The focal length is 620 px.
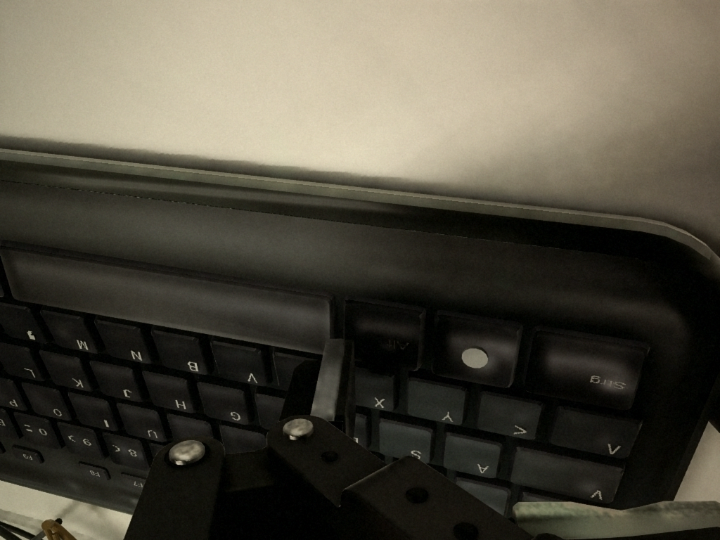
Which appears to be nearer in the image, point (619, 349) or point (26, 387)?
point (619, 349)

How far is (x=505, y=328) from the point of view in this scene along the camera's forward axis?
0.475 ft

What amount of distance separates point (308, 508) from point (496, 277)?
6.6cm

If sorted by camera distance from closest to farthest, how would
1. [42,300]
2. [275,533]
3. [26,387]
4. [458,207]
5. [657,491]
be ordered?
[275,533], [458,207], [657,491], [42,300], [26,387]

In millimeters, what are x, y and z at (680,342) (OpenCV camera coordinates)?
(71, 16, 136)

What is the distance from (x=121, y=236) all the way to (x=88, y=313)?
34 mm

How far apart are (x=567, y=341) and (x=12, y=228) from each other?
0.502 ft

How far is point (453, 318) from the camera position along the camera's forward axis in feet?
0.485

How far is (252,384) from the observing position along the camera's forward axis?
18.5 cm

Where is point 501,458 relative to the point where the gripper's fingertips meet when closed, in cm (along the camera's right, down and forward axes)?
(-0.3, 3.1, 0.6)

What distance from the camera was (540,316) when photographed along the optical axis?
5.61 inches

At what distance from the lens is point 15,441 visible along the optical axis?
0.247 metres

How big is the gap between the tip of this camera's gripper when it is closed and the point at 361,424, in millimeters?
49

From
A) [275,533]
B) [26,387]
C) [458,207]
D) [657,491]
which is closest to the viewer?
[275,533]

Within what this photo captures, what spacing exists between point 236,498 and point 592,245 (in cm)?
8.7

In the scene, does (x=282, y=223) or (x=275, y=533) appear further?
(x=282, y=223)

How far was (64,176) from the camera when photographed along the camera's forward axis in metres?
0.164

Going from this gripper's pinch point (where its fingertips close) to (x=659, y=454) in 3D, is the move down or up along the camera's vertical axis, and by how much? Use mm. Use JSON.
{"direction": "down", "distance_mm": 26}

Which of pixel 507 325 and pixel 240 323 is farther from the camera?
pixel 240 323

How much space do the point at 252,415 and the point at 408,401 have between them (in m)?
0.054

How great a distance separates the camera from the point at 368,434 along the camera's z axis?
0.180 meters

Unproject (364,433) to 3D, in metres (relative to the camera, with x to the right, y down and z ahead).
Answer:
(0.001, 0.047, 0.179)

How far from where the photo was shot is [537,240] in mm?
135

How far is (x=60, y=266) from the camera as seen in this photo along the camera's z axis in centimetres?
17.5

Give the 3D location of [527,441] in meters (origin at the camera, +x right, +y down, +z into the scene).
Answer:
(0.045, 0.046, 0.166)

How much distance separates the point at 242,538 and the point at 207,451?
0.051ft

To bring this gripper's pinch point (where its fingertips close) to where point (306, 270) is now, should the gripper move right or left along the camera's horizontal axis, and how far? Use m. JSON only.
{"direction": "left", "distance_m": 0.056}
